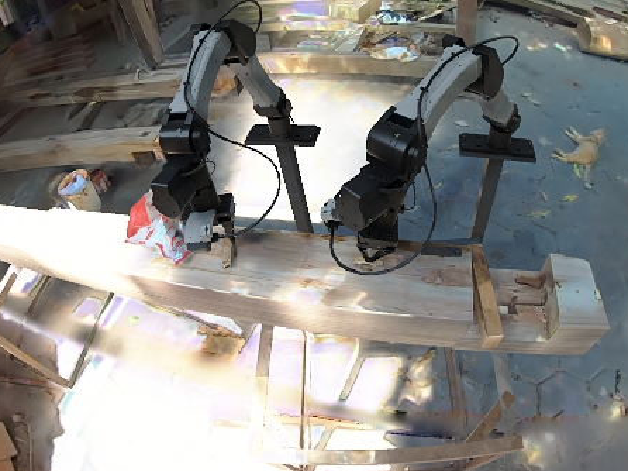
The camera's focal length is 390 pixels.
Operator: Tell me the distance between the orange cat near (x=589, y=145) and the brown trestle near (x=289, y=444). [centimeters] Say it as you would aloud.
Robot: Two hundred eight centimetres.
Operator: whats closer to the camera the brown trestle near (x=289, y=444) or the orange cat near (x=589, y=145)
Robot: The brown trestle.
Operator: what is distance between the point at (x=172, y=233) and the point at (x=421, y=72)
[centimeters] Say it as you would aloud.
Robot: Two hundred four centimetres.
